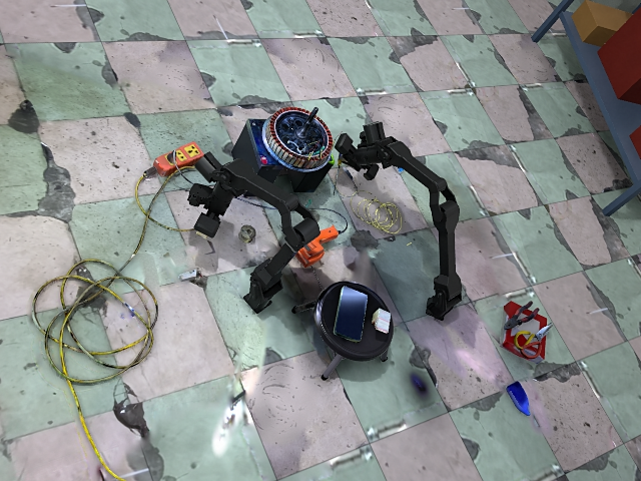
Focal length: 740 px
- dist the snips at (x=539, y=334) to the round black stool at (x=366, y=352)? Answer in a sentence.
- The snips at (x=539, y=334) and the round black stool at (x=366, y=352) are 0.73 m apart.
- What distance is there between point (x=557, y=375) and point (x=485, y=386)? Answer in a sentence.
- The actual distance between point (x=557, y=375) and point (x=485, y=386) is close to 0.31 m.
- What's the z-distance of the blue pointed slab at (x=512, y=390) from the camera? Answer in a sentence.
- From where the picture was taken, the blue pointed slab at (x=512, y=390) is about 2.37 m away.
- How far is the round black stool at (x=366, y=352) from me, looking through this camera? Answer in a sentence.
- Relative to the camera, the round black stool at (x=366, y=352) sits at a depth of 2.09 m.
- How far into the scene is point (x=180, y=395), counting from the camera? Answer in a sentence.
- The distance between the lens and point (x=180, y=395) is 1.93 m.
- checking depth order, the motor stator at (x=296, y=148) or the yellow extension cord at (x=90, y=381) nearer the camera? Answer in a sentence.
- Comparing the motor stator at (x=296, y=148) with the yellow extension cord at (x=90, y=381), the nearer to the camera is the yellow extension cord.
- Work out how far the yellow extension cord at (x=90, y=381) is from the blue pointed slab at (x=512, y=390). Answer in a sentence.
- distance from the yellow extension cord at (x=90, y=381) to the blue pointed slab at (x=512, y=390) is roughly 1.30 m
